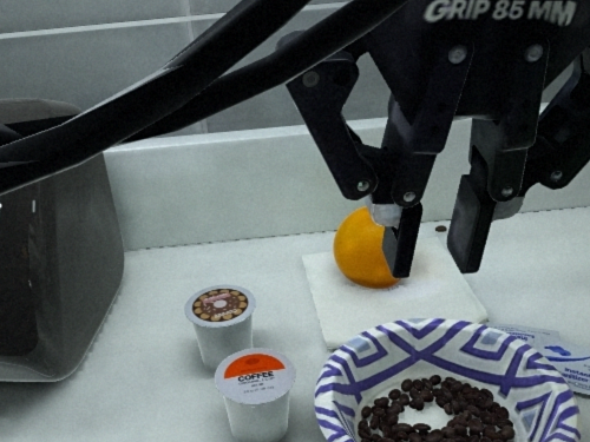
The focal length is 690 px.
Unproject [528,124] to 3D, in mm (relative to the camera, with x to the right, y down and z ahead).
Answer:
(80, -33, 241)

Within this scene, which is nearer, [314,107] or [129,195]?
[314,107]

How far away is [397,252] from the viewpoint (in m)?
0.279

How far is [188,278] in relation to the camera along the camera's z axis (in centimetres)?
60.1

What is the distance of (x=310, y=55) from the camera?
0.353ft

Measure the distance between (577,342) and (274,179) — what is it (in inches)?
11.10

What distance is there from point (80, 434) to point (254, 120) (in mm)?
302

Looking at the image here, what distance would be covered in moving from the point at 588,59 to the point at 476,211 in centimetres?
6.7

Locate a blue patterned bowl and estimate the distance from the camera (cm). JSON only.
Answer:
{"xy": [538, 421], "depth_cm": 41.2}

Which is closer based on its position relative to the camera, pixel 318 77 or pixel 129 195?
pixel 318 77

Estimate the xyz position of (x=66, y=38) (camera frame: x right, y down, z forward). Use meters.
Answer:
(-0.187, -0.150, 0.568)

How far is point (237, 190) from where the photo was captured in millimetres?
626

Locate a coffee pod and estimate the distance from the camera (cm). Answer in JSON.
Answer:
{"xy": [251, 377], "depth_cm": 41.8}

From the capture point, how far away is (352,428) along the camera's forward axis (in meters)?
0.422

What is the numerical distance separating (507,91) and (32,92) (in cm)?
46.5

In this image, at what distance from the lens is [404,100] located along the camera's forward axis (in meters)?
0.240

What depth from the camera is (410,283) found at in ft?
1.867

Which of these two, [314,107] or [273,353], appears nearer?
[314,107]

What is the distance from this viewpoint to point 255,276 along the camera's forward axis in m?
0.597
